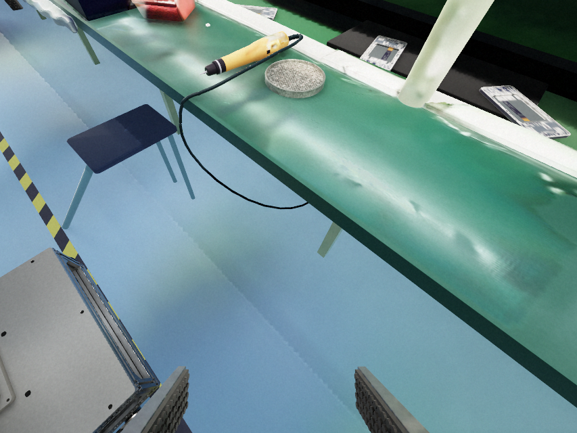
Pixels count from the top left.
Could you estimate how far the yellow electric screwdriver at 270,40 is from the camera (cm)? ~50.8cm
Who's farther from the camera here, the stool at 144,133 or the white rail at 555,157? The stool
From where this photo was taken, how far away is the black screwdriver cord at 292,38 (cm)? ~54.6cm
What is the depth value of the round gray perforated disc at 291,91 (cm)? ~45.3cm
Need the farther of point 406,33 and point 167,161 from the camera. Point 167,161
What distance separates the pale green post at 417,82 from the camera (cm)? ~45.1cm
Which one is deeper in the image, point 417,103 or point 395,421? Point 417,103
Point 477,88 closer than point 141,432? No
